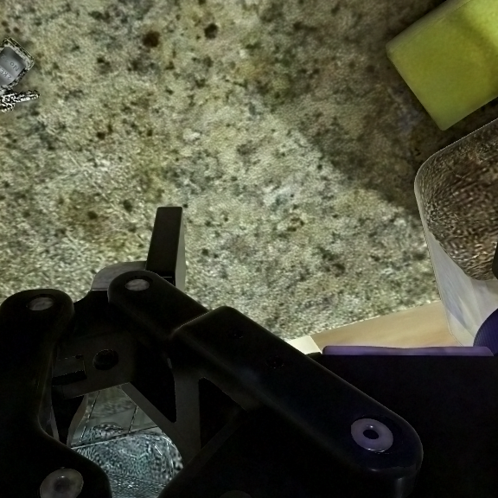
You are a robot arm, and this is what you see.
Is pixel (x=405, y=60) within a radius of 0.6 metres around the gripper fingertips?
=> yes
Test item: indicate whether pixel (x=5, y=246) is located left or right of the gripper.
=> left
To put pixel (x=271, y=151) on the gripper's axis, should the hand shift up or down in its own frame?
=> down
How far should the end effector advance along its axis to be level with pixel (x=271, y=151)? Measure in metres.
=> about 0.264 metres
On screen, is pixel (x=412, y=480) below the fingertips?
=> yes
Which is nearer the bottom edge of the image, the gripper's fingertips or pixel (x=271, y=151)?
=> the gripper's fingertips
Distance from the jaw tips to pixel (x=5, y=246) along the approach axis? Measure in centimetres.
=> about 31.3 centimetres
